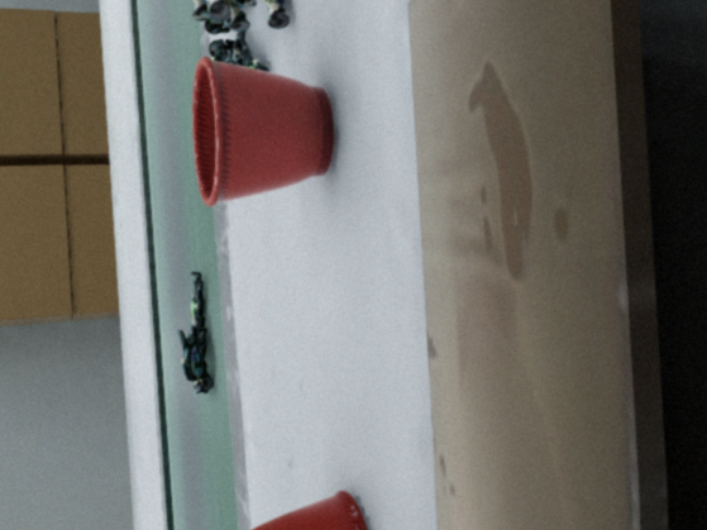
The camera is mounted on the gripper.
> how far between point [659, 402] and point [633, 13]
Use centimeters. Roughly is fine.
Estimated: 3 cm.
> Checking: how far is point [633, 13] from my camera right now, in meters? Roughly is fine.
The depth is 0.07 m.
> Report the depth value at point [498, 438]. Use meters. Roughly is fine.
Approximately 0.12 m.
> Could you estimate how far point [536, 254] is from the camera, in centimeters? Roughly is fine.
The depth is 10 cm.
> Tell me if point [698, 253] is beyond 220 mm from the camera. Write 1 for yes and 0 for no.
0
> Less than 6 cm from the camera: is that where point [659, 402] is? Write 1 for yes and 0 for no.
0
